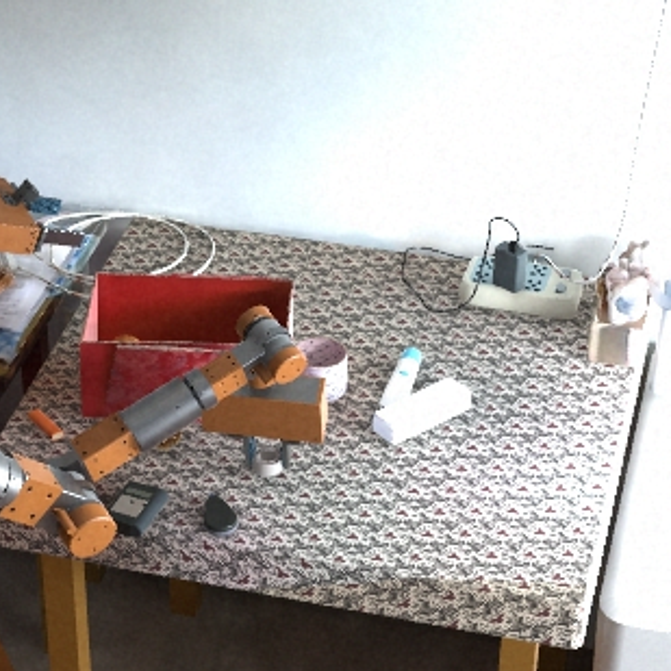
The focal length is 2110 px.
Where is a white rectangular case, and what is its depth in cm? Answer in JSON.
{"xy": [389, 422], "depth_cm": 284.8}
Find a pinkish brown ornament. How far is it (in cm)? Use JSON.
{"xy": [641, 270], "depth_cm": 302.2}
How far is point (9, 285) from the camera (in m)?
3.220
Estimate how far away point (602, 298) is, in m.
3.048
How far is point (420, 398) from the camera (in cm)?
289.0
